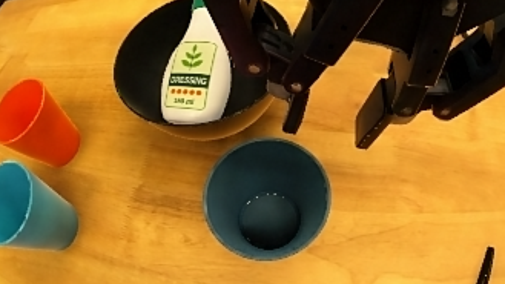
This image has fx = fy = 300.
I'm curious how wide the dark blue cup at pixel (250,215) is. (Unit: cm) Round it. 8 centimeters
